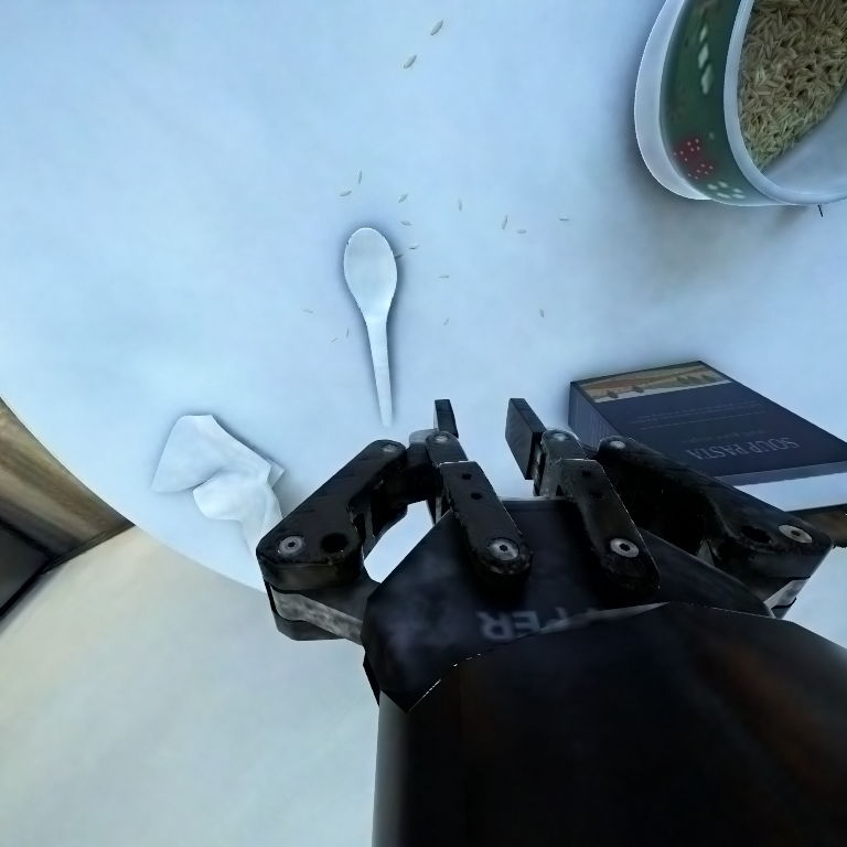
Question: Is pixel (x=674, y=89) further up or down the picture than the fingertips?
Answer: Up

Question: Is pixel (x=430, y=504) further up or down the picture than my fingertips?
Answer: Down

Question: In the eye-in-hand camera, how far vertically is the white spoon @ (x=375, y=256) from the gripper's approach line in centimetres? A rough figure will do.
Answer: 7 centimetres up

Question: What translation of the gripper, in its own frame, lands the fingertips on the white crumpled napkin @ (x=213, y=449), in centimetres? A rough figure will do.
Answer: 20 centimetres left, then 8 centimetres down, then 11 centimetres forward

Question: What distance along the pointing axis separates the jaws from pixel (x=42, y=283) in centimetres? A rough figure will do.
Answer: Around 11 centimetres

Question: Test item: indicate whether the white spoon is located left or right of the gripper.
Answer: Left

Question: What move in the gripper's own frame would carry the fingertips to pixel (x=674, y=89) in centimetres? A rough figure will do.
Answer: 9 centimetres right, then 13 centimetres up, then 5 centimetres forward

